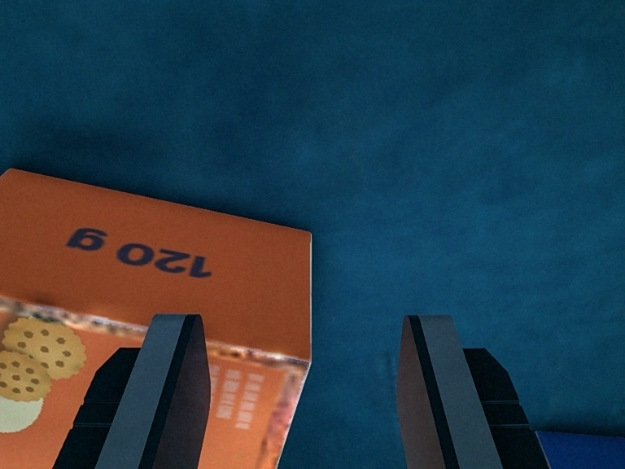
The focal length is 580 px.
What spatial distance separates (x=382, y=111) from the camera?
14.9cm

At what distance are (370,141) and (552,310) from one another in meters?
0.084

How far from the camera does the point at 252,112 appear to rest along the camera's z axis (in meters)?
0.149

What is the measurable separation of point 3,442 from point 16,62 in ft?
0.303

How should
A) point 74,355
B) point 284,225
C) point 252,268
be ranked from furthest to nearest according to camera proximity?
point 284,225 > point 252,268 > point 74,355

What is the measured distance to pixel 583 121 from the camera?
0.493 ft

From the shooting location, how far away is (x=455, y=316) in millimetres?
186

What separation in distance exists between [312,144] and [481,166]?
0.151ft

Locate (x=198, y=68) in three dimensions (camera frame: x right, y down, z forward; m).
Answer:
(-0.028, -0.041, 0.143)

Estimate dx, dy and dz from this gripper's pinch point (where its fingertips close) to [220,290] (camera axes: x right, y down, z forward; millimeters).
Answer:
(-20, -10, 43)

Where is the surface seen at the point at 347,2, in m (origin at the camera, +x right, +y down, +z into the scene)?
(0.008, -0.054, 0.134)

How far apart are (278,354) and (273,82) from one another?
6.7cm

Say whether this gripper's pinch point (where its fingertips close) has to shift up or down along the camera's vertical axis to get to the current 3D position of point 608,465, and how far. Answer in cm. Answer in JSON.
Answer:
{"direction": "down", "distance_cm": 5.8}

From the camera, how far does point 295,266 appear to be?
151 millimetres

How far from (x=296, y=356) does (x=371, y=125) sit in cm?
6.3

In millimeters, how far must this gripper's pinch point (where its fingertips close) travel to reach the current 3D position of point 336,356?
104

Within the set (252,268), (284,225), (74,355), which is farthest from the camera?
(284,225)

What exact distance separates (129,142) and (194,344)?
0.082 meters

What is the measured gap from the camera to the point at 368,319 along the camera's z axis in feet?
0.611

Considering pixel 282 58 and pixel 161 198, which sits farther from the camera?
pixel 161 198

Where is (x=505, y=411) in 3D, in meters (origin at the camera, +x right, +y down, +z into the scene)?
(0.026, 0.024, 0.079)

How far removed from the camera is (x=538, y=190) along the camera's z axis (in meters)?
0.161

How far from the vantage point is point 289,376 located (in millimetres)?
126

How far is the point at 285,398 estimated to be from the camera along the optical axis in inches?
5.10

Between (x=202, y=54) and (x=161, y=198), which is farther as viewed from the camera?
(x=161, y=198)

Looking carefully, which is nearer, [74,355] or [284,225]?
[74,355]

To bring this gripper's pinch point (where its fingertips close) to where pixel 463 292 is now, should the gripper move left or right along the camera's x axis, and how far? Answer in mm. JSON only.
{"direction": "right", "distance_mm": 49}
